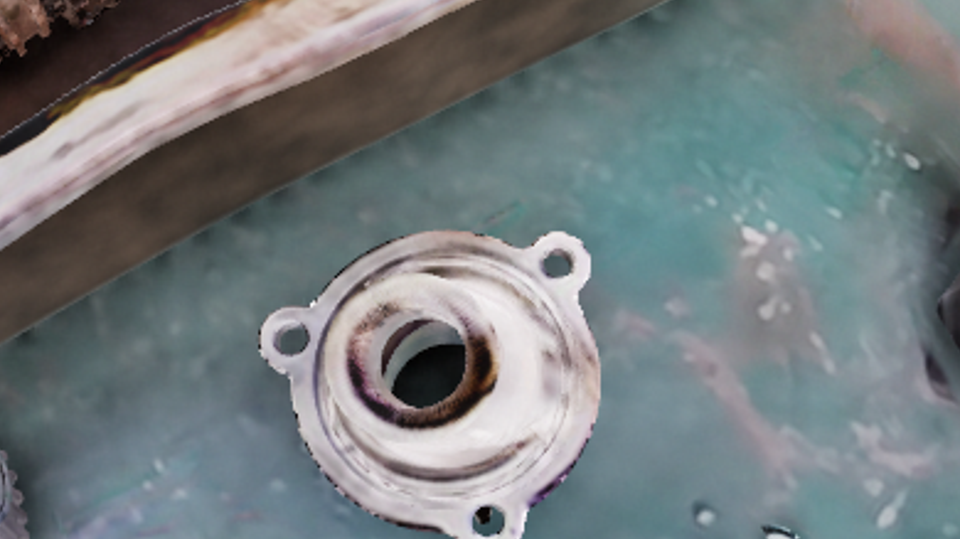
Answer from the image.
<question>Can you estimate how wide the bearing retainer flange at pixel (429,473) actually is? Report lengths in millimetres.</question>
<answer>79</answer>
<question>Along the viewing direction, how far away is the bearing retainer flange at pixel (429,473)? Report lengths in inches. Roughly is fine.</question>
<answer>6</answer>
